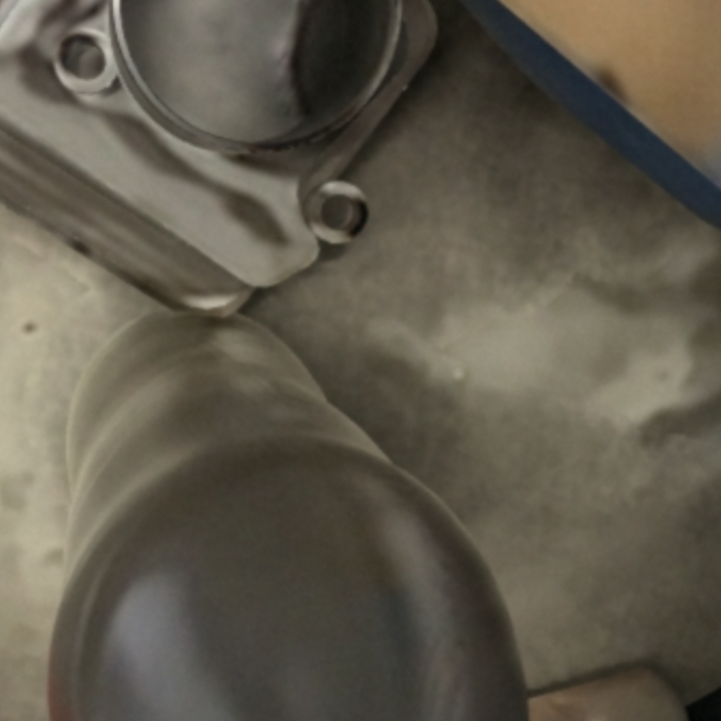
**how far away is the spot at pixel (508, 18) from the translucent plastic bottle at (265, 557)
I need it in inches. Return JSON.**
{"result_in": 6.0}

**Distance of the spot at pixel (463, 696) from the lens? I need it in inches. Return JSON.**
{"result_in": 5.9}

**From the viewpoint of this shot, is the translucent plastic bottle at (265, 557) under 4.5 inches away? Return JSON.**
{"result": false}

**Between the spot at pixel (229, 679) and the spot at pixel (286, 257), how much farther out is the latter? I need it in inches. Return JSON.**
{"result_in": 6.1}

**Calculate the distance from the grey finned cylinder block at (139, 120) to the spot at pixel (154, 547). I need it in inches. Return JSON.**
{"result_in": 6.1}

**Which is nearer to us in this shot, the spot at pixel (295, 442) or the grey finned cylinder block at (139, 120)? Return JSON.**
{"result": "spot at pixel (295, 442)"}

